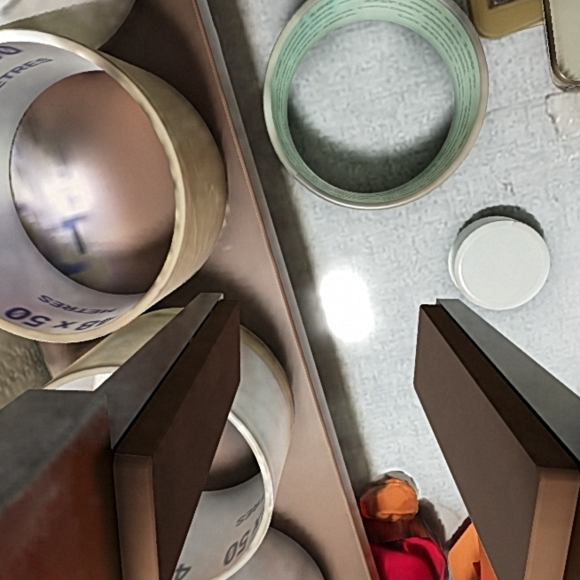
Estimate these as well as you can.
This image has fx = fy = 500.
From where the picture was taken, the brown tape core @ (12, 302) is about 16 centimetres away.
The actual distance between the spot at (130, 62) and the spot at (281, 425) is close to 13 centimetres.
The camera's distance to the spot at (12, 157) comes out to 18 centimetres.
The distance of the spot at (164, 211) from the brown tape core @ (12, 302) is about 6 centimetres.
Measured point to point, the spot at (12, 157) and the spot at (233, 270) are 9 centimetres apart.
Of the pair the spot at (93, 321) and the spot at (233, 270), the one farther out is the spot at (233, 270).
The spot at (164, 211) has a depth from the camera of 18 centimetres.
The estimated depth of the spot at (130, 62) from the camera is 17 centimetres.
